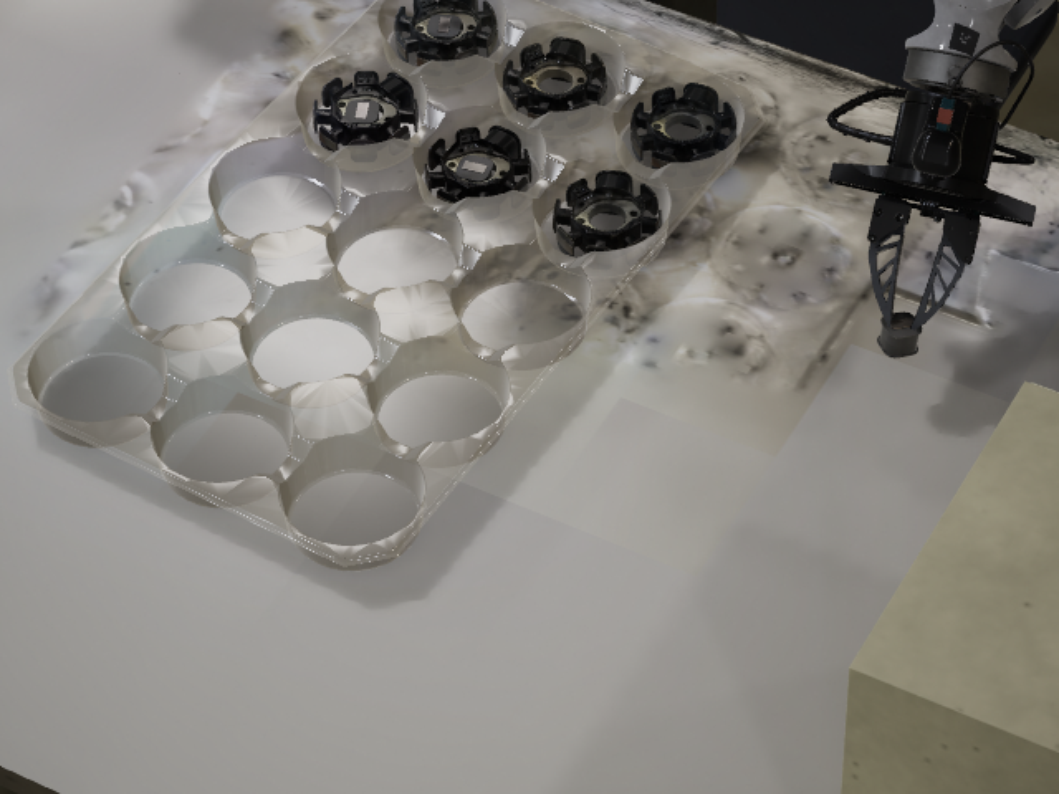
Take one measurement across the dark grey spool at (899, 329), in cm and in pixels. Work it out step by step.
True size ≈ 3.6 cm
Edges: (895, 358), (903, 311)
Size in the image = sqrt((903 - 895)^2 + (358 - 311)^2) = 48 px
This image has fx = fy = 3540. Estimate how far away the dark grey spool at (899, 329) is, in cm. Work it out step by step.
Depth = focal length * true size / size in the image = 3540 * 3.6 / 48 = 265.5 cm
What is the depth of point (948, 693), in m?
2.123
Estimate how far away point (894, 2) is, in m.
3.461
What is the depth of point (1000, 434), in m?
2.262
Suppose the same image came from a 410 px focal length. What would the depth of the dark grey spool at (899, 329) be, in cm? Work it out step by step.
Depth = focal length * true size / size in the image = 410 * 3.6 / 48 = 30.8 cm
